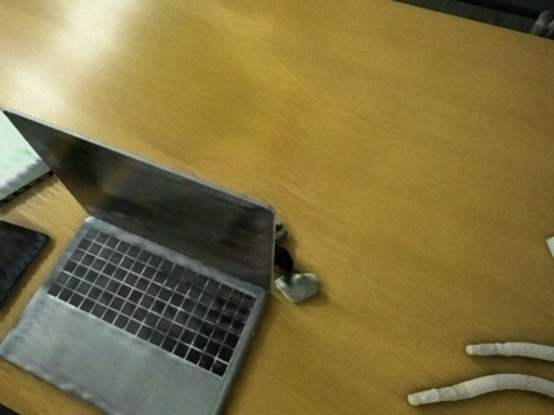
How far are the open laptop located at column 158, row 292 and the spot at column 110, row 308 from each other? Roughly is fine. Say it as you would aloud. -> Seven centimetres.
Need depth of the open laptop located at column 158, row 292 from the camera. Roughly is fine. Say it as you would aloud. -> Fifty centimetres.
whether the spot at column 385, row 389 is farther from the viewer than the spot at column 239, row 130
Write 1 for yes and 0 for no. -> 0
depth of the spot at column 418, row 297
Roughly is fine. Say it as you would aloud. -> Fifty centimetres.
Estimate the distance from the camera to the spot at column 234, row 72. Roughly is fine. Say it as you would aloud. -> Sixty-eight centimetres.
